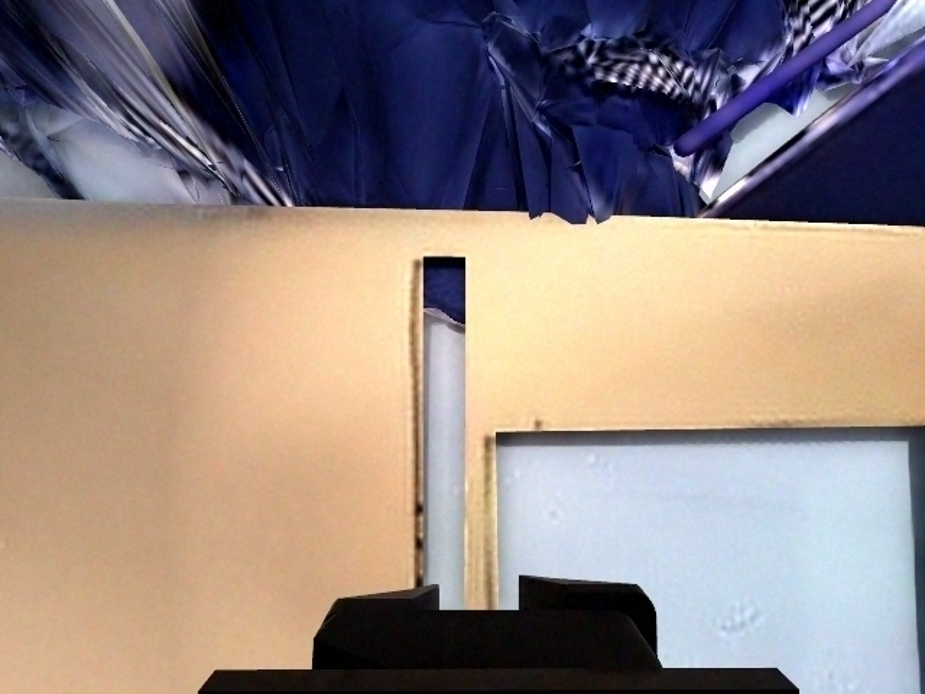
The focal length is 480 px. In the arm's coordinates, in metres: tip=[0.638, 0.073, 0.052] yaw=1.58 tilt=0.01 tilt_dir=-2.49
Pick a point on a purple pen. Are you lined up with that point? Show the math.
Purple pen: at (843, 32)
Where the gripper would land: (476, 565)
Offset right in the picture ~ 0.167 m
Offset up in the picture ~ 0.239 m
Picture right, in the arm's axes = (cos(yaw), sin(yaw)) = (cos(1.58), sin(1.58)) = (-0.009, 1.000)
Picture up, in the arm's axes = (-sin(yaw), cos(yaw)) = (-1.000, -0.009)
Move = offset right * picture right + offset up * picture up = 0.167 * (-0.009, 1.000) + 0.239 * (-1.000, -0.009) = (-0.241, 0.165) m
Target = tip + move = (0.638, 0.073) + (-0.241, 0.165) = (0.397, 0.238) m
Distance to move = sqrt((-0.241)**2 + 0.165**2) = 0.292 m
Lined up (within 0.02 m)? 0.292 >= 0.02, so no
